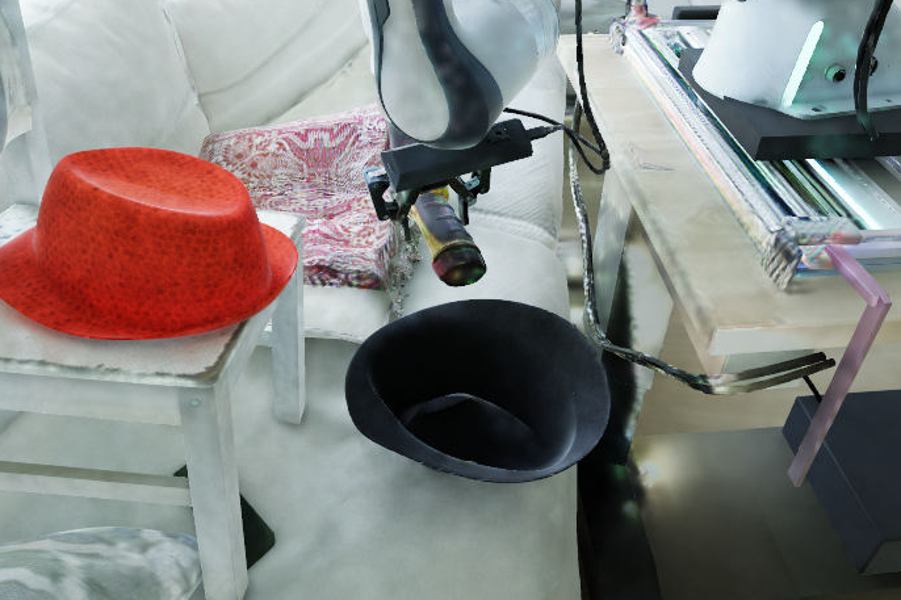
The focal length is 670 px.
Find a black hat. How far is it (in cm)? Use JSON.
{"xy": [456, 368], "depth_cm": 78.3}
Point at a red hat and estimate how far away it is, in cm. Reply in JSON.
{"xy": [133, 263], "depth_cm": 52.0}
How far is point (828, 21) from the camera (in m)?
0.572
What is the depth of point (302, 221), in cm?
71.8
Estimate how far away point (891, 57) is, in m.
0.612
